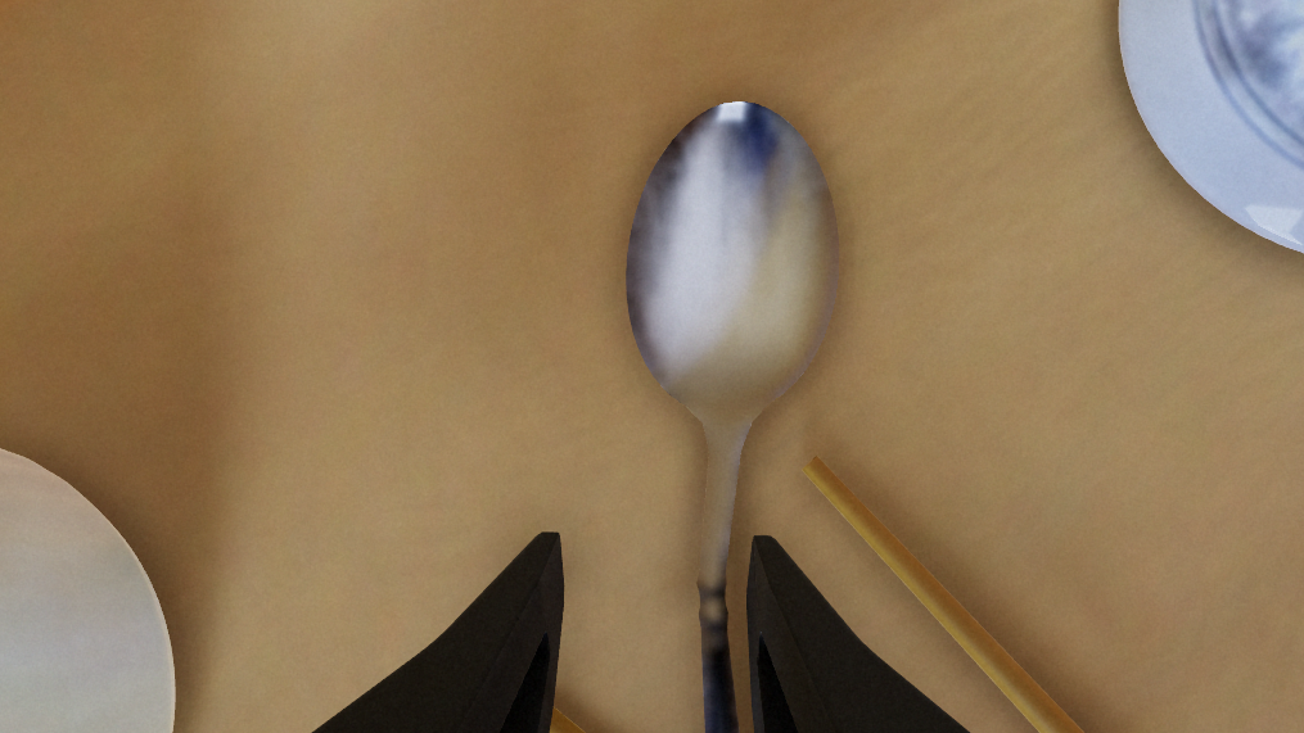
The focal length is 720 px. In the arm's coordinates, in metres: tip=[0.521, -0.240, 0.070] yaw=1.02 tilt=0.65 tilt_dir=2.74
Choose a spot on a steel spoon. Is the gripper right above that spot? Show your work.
Steel spoon: pixel (757, 218)
Spot straight below the gripper: (669, 550)
Error right in the picture ≈ 0.015 m
Error up in the picture ≈ 0.060 m
Picture right, in the arm's axes = (cos(yaw), sin(yaw)) = (cos(1.02), sin(1.02)) = (0.523, 0.852)
Picture up, in the arm's axes = (-sin(yaw), cos(yaw)) = (-0.852, 0.523)
Move = error right × picture right + error up × picture up = 0.015 × (0.523, 0.852) + 0.060 × (-0.852, 0.523) = (-0.043, 0.044) m
Target = tip + move = (0.521, -0.240) + (-0.043, 0.044) = (0.478, -0.196) m
Length of the move = √((-0.043)² + 0.044²) = 0.062 m
Lined up (within 0.02 m)? 0.062 ≥ 0.02, so no
